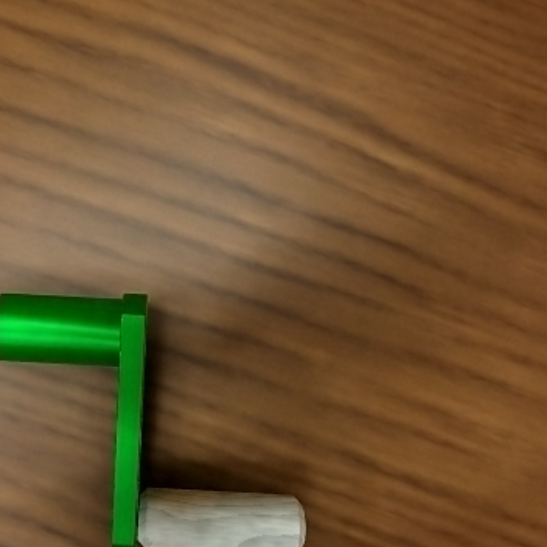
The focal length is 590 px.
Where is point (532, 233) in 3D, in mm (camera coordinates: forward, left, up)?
(185, -69, 10)

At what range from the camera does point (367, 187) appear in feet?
0.573

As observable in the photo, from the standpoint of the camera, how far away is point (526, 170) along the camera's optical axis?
186mm

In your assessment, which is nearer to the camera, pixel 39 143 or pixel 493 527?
pixel 39 143

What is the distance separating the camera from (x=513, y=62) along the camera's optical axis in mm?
187

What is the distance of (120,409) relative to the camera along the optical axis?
13.6cm

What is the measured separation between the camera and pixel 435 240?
178 mm

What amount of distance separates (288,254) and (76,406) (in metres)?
0.072

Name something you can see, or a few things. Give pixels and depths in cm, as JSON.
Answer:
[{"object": "crank", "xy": [39, 325], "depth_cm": 13.3}]

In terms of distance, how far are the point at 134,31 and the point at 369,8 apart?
65 millimetres

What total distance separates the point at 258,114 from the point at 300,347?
0.065 m

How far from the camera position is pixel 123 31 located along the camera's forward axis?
0.532 ft

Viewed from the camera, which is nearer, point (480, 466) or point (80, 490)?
point (80, 490)

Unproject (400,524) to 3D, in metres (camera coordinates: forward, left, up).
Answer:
(0.169, -0.034, -0.070)

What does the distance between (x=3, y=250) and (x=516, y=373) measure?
0.479ft

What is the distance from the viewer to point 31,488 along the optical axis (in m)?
0.146

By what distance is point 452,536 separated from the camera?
17.2cm

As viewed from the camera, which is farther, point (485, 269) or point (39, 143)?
point (485, 269)
